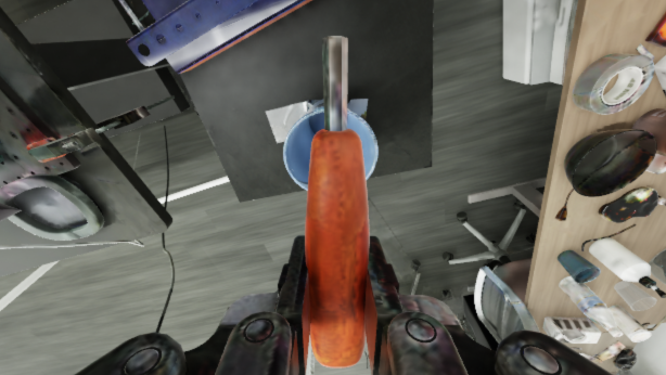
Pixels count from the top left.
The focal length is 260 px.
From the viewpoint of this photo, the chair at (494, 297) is forty-eight inches away.
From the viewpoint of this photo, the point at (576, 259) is thirty-two inches away.
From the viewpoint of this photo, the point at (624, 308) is forty inches away.
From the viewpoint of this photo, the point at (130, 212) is seventeen inches away.
